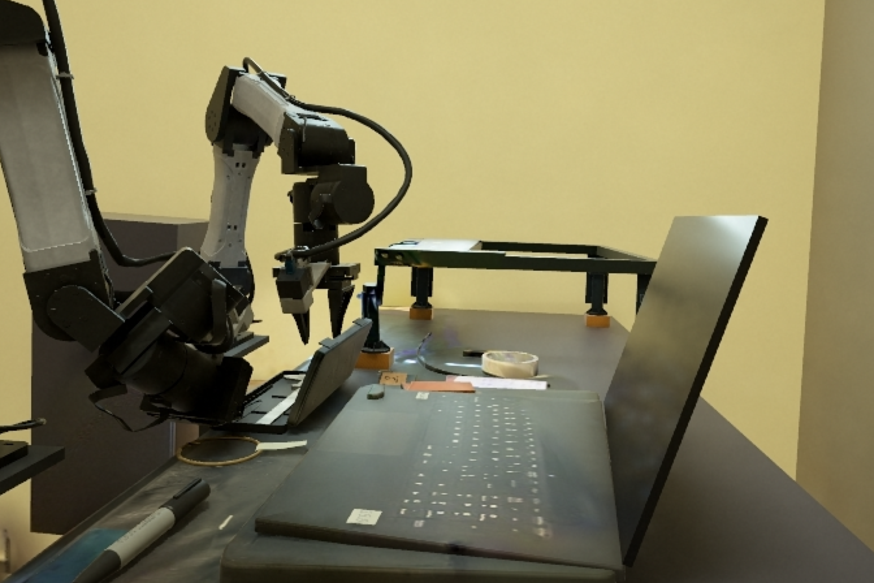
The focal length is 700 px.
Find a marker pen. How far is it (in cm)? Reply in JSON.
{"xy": [130, 543], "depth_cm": 48.2}
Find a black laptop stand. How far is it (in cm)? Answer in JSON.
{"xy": [325, 569], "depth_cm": 44.1}
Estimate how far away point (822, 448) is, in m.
1.643
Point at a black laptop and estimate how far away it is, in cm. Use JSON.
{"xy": [481, 495], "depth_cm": 53.8}
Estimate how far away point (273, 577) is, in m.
0.442
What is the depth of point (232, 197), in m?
1.103
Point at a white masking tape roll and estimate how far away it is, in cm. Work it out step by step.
Position in the image: (524, 370)
Opposite edges: (482, 365), (538, 365)
Span in pixels = 538 − 482 = 56 px
Physical span ≈ 8.6 cm
Distance = focal length × physical span / span in pixels = 700 × 8.6 / 56 = 107.5 cm
